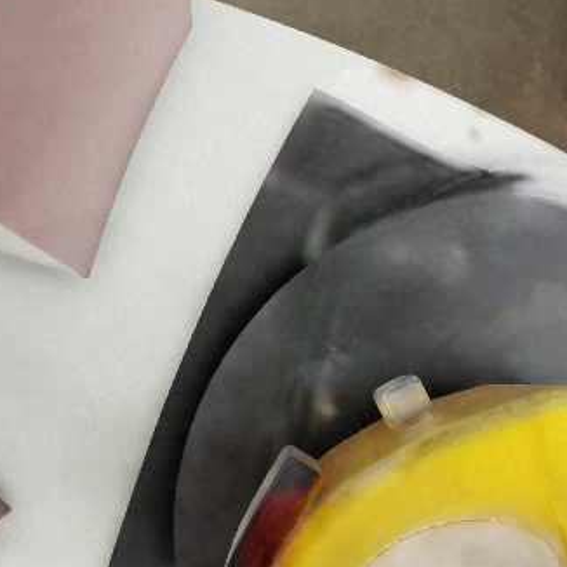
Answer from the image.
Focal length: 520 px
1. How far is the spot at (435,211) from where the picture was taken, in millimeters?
It's about 144mm away.
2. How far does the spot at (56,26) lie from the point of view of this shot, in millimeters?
Approximately 79mm.
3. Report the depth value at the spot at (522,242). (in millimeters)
About 145mm.
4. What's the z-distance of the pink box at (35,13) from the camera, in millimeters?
71mm from the camera.
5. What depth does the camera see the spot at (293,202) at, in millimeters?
Maybe 151mm.
